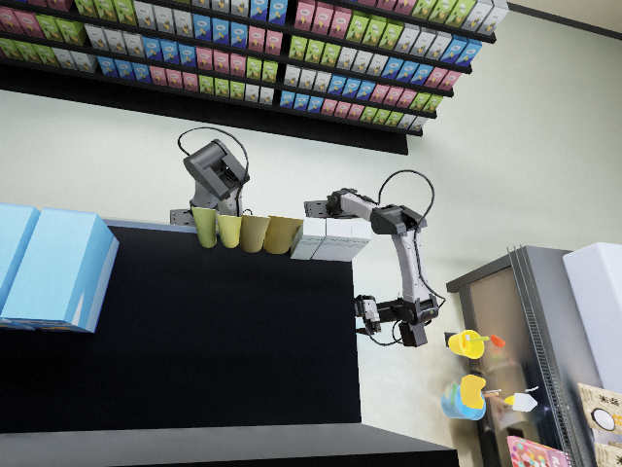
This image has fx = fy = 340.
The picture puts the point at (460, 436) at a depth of 7 feet.
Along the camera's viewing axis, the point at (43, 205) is 7 feet out.
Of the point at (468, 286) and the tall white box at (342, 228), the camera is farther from the point at (468, 286).
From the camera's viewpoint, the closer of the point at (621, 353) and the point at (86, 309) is the point at (86, 309).
